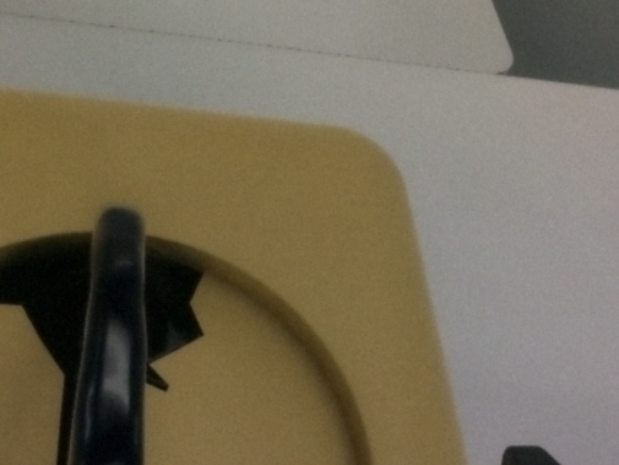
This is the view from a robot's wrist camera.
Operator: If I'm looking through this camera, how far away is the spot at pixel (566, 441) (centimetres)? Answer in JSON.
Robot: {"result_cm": 40.5}
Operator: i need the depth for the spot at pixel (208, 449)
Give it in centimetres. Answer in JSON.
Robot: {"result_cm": 18.2}
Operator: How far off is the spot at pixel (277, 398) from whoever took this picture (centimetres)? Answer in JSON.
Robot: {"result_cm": 19.4}
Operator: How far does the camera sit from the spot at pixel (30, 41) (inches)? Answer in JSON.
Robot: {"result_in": 18.2}
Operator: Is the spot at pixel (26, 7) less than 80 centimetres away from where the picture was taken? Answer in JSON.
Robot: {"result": true}
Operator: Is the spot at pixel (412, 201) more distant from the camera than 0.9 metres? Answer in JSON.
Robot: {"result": false}
